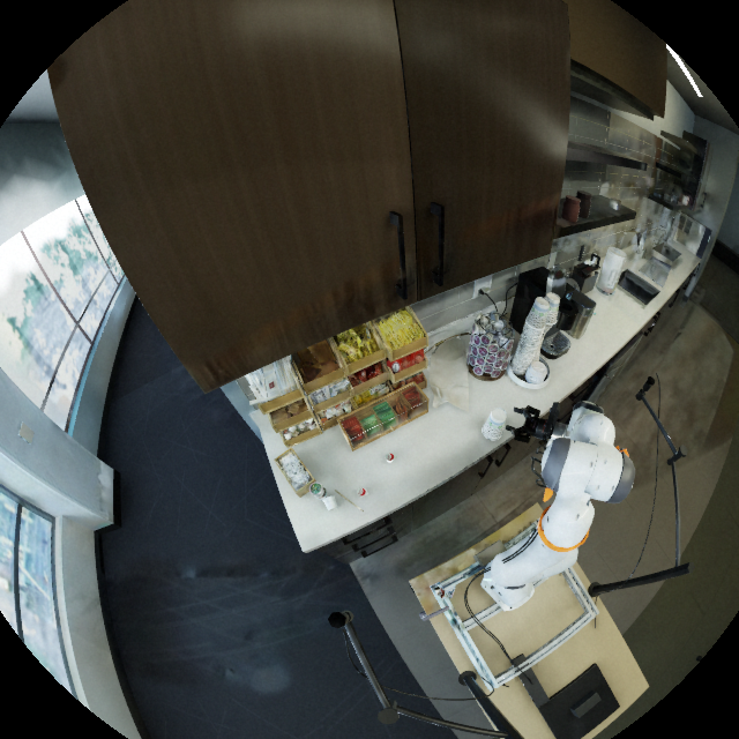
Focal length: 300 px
(1) distance camera the wooden tea box seen at x=358, y=426
Report lengths in centimeters. Round it. Just the number.
Solution: 115
(2) Give the depth of the wooden rack seen at x=396, y=363 relative to the camera. Report lengths in centimeters. Round it. Just the number.
Solution: 119
(3) is the camera less than 100 centimeters away from the door seen at x=463, y=131
True or false?
Solution: True.
(4) Tell me the distance from the viewpoint to the white packets seen at x=296, y=471. Report lengths in centimeters. Round it. Just the number.
Solution: 109
(5) Can you tell how far point x=319, y=194 is from the camera (centimeters)? Round it. Just the number.
Solution: 49
(6) How far is the wooden tea box seen at x=358, y=426 away from the door seen at x=463, y=131 (centimeters)? Round it. Just the number.
Solution: 102
(7) How far back from the lens is the wooden condiment organizer seen at x=315, y=372 (centimeters)? Round it. Just the number.
Solution: 109
